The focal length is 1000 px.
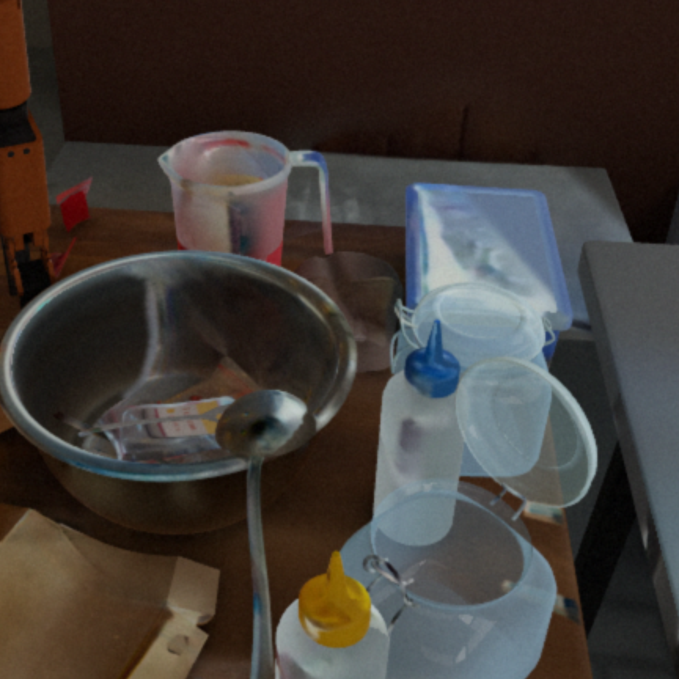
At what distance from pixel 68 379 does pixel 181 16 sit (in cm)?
89.7

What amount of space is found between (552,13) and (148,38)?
23.72 inches

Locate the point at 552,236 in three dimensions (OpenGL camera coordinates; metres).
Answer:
(0.184, 0.093, -0.913)

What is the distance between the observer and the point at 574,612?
2.197 ft

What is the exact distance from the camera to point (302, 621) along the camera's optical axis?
0.483 metres

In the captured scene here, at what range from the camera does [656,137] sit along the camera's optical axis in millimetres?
1584

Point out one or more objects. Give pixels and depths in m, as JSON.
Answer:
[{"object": "steel ladle", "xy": [252, 425], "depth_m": 0.617}, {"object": "steel mixing bowl", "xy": [220, 308], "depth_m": 0.813}, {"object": "jar", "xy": [456, 618], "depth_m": 0.550}]

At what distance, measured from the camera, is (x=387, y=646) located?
1.642ft

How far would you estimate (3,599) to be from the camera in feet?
2.074

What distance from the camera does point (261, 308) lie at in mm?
800

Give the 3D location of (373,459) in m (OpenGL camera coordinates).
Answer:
(0.023, -0.090, -0.770)

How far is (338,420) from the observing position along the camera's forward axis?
804 mm

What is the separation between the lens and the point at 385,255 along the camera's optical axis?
39.53 inches
